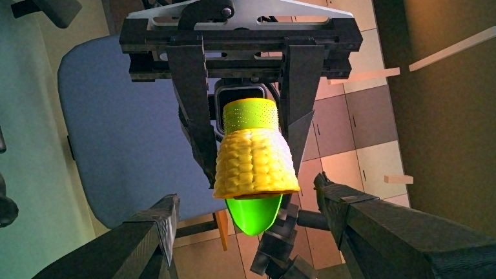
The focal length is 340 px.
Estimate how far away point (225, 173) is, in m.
0.139
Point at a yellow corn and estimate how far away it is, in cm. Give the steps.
Pixel: (258, 166)
Edge pixels: (250, 98), (256, 198)
Size in pixels = √((256 − 250)² + (198 − 98)²) = 100 px
Real size ≈ 4.3 cm
Depth = focal length × real size / size in pixels = 340 × 4.3 / 100 = 14.6 cm
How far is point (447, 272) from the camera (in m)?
0.072
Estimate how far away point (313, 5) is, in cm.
21.6
